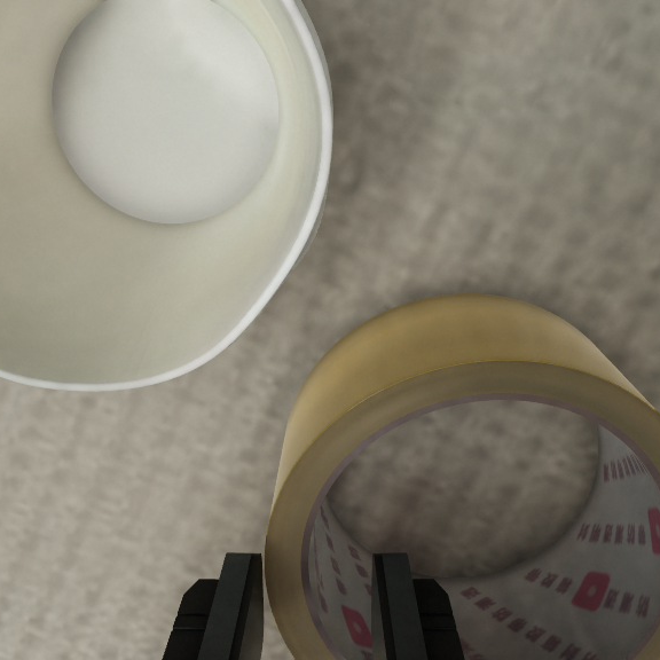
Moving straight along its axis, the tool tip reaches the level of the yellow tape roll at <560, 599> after 0.039 m.
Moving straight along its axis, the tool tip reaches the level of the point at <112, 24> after 0.052 m.
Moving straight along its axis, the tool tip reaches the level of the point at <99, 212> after 0.045 m.
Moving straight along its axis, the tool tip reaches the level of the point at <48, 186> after 0.037 m.
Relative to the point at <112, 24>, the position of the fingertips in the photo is lower.
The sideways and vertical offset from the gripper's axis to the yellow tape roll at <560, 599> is 0.061 m right and 0.026 m down.
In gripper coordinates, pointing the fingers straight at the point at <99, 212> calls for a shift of 0.049 m left and 0.071 m up.
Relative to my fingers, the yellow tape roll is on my right.
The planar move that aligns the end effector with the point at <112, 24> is 0.044 m left and 0.111 m up.
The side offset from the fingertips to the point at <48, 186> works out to 0.057 m left.
